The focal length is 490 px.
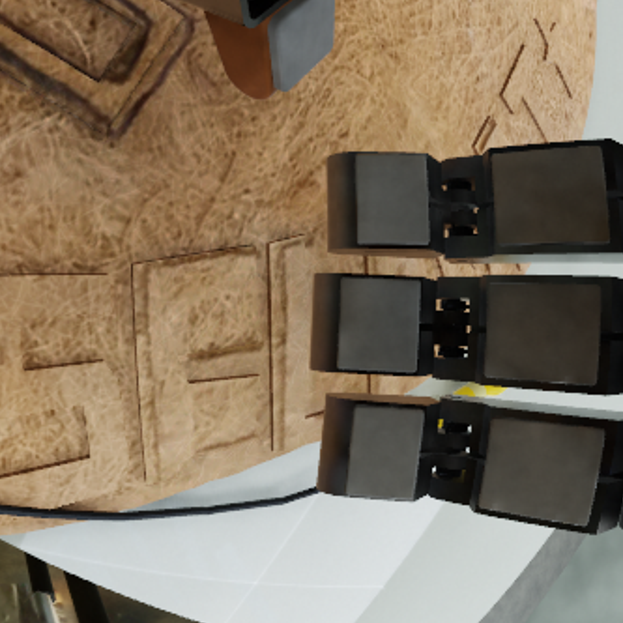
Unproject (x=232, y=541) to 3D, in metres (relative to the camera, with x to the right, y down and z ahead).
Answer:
(-0.036, 0.113, 0.218)

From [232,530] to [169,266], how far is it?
136 mm

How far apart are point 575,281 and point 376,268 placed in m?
0.10

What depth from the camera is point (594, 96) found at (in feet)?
1.03

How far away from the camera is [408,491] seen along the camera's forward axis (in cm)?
13.0

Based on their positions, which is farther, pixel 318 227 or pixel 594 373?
pixel 318 227

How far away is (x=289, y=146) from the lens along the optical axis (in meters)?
0.17

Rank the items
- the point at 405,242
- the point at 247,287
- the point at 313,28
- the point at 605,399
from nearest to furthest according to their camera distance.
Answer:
the point at 313,28 < the point at 405,242 < the point at 247,287 < the point at 605,399

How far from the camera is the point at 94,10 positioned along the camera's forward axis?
11.6cm

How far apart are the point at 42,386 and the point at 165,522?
0.296 feet

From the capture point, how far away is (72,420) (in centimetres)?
15.0

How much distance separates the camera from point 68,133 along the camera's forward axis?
0.12 metres

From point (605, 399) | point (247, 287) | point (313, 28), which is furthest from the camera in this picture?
point (605, 399)

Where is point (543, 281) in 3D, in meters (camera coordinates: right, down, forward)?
(0.064, -0.008, 0.124)

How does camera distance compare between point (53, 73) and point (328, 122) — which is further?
point (328, 122)

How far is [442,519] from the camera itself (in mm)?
340

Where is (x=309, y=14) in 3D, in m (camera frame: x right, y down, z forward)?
(0.002, -0.067, 0.096)

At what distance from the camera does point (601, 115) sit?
327mm

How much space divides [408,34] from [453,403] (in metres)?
0.15

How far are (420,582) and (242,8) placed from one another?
0.41 meters

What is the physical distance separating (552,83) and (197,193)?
0.24 metres

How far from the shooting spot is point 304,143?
6.81 inches

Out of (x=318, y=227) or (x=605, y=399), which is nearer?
(x=318, y=227)
